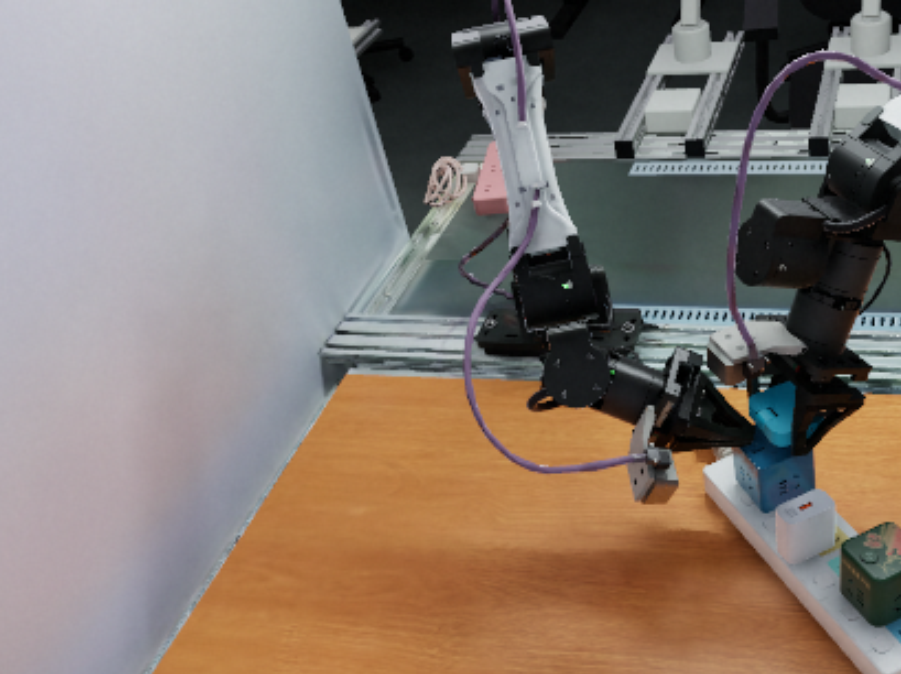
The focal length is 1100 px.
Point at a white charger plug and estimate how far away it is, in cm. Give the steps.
Location: (794, 531)
Endpoints: (805, 493), (805, 558)
Span in pixels = 558 - 493 = 65 px
Real span ≈ 6.0 cm
Depth = focal length * real span / span in pixels = 1100 * 6.0 / 65 = 101.5 cm
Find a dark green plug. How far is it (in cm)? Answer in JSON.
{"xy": [875, 564], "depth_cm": 91.0}
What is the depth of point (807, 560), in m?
1.000
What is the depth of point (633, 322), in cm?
135.5
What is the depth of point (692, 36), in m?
1.856
